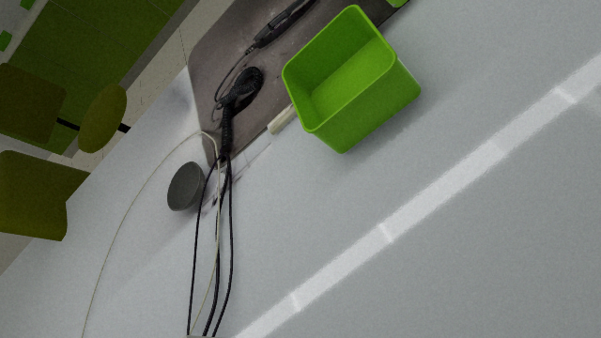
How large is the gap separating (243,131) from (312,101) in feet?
0.484

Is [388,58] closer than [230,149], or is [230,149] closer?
[388,58]

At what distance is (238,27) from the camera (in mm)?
788

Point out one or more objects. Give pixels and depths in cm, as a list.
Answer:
- green basket (345, 68): 53.7 cm
- clear lighter (274, 125): 58.0 cm
- grey bowl (184, 197): 67.6 cm
- black dental handpiece (280, 20): 64.8 cm

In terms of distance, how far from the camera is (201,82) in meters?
0.805

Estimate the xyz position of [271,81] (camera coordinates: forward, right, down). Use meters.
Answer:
(0.642, -0.048, -0.148)

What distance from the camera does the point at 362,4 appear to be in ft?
1.856

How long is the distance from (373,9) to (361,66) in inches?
3.75

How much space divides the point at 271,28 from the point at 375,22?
0.199m

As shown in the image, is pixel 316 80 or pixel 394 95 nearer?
pixel 394 95

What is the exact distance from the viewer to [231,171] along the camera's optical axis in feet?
2.003

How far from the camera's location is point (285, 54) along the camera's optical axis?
0.646 m

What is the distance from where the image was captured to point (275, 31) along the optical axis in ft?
2.158

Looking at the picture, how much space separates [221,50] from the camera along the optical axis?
2.629 feet

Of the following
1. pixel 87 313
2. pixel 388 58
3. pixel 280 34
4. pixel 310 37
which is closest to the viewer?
pixel 388 58

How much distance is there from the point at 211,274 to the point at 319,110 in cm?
28.2

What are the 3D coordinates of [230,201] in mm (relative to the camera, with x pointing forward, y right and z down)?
(585, -107, 50)

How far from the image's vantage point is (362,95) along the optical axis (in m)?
0.417
